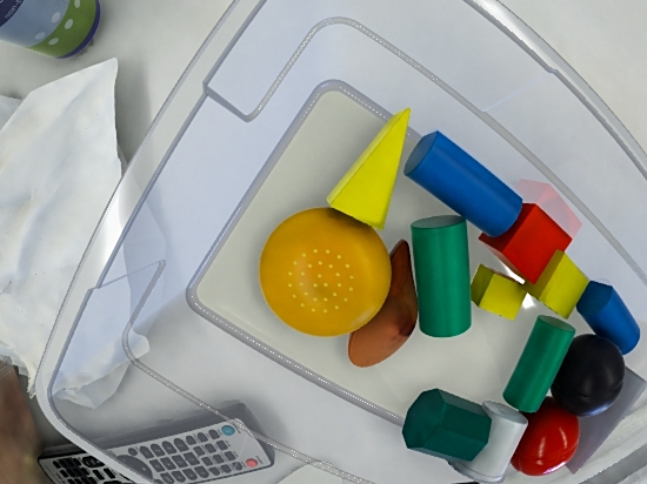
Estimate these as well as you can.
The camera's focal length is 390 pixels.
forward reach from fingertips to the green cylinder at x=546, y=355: 96 mm.
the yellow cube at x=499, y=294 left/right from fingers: Right by 113 mm.
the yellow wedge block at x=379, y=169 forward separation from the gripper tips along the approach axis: 110 mm.
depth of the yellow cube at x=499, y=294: 193 mm.
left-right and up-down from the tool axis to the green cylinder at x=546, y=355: Right by 154 mm and down by 41 mm.
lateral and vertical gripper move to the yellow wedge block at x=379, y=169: Right by 38 mm and up by 67 mm.
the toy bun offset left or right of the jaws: Right by 18 mm.
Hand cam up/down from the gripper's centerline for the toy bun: Up.
